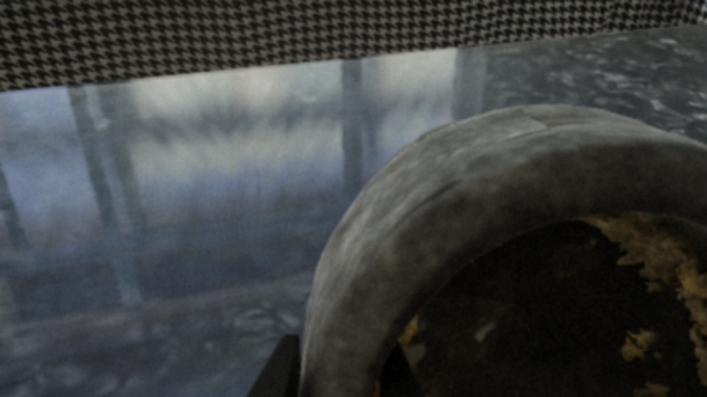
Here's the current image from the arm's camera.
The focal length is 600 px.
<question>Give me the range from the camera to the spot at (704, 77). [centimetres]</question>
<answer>50.3 cm</answer>
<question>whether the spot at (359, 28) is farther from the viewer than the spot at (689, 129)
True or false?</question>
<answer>True</answer>
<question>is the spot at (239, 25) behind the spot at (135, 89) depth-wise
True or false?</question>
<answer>True</answer>
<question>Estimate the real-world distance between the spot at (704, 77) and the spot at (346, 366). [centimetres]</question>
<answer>51.9 cm</answer>
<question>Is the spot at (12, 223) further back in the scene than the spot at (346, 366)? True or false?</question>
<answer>True</answer>
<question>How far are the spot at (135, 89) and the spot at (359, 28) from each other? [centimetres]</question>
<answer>74.0 cm</answer>
